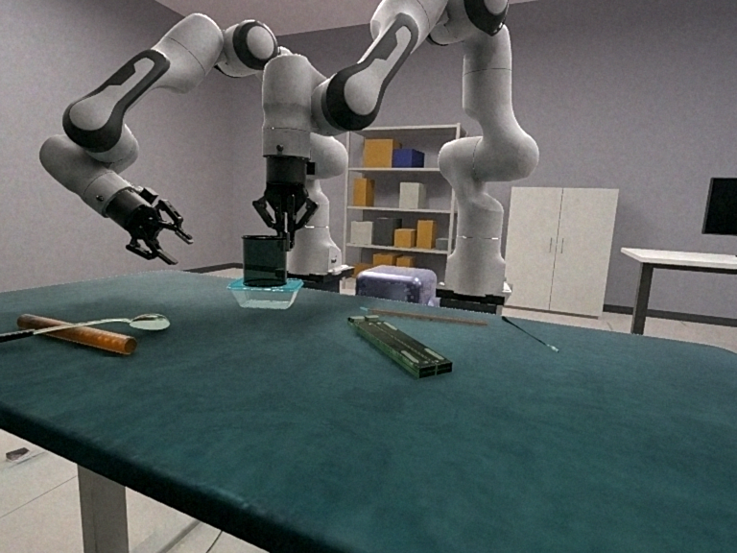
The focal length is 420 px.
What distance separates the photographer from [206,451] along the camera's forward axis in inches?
14.59

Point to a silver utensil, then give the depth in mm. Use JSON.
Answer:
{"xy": [143, 322], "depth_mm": 657}

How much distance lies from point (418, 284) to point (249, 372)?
709 mm

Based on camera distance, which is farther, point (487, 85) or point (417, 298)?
point (417, 298)

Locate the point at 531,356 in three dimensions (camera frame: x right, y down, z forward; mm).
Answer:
(254, 125, 654)

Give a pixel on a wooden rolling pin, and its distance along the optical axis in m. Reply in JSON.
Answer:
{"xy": [130, 343], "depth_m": 0.588}

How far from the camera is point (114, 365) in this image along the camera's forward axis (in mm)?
551

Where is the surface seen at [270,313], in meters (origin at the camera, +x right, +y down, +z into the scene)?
(-0.198, 0.074, 0.843)

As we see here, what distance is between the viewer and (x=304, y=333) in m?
0.72

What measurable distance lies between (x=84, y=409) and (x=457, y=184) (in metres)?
0.88

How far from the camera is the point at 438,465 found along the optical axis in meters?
0.37

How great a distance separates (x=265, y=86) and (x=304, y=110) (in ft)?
0.26

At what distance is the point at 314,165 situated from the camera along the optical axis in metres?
0.84

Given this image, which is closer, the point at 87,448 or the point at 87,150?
the point at 87,448

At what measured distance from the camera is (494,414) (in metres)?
0.46

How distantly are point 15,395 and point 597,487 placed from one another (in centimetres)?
58.7

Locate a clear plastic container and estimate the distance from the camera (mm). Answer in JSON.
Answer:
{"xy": [278, 300], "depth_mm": 861}

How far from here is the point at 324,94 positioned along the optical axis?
0.71 meters

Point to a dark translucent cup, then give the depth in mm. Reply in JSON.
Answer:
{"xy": [271, 252], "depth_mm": 783}

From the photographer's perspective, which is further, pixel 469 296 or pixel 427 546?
pixel 469 296

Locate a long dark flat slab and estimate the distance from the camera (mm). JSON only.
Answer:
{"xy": [404, 349], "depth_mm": 615}

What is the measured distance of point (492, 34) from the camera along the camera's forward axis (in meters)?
0.89
